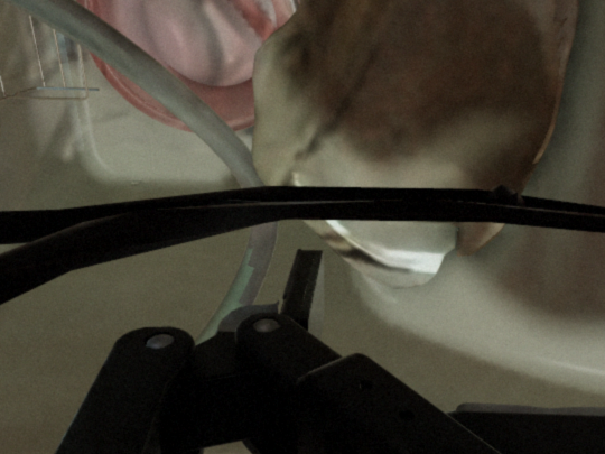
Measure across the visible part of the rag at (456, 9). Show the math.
True size ~ 11.8 cm
Opposite edges: (299, 4), (578, 14)
Size in the image = sqrt((578 - 299)**2 + (14 - 4)**2) = 279 px
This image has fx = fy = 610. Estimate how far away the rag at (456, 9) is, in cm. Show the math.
Depth = focal length * true size / size in the image = 610 * 11.8 / 279 = 25.8 cm
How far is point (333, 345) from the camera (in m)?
0.353
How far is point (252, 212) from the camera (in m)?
0.069
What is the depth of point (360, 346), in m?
0.353
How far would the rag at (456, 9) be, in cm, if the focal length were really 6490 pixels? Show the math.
Depth = focal length * true size / size in the image = 6490 * 11.8 / 279 = 274.5 cm
